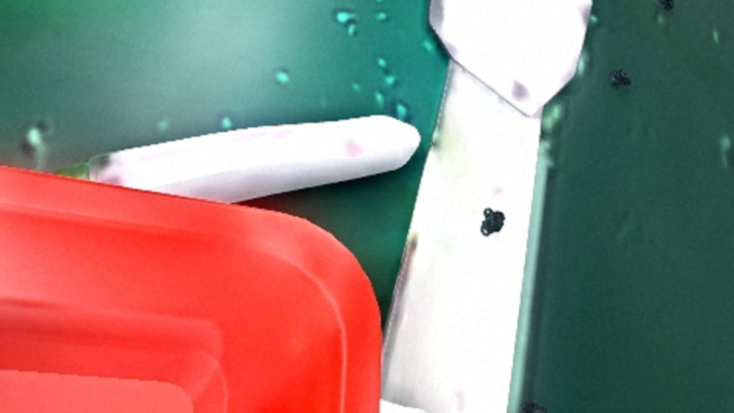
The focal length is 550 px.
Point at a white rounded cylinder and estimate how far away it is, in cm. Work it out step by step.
Pixel: (314, 151)
Edges: (249, 129), (261, 196)
Apparent size = √((261 − 249)² + (196 − 129)²) = 68 px
Actual size ≈ 2.4 cm
Depth = focal length × actual size ÷ apparent size = 550 × 2.4 ÷ 68 = 19.4 cm
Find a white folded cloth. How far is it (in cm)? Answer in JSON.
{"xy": [509, 42], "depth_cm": 28.1}
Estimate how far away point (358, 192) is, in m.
0.23
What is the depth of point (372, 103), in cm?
24.6
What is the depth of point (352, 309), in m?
0.10
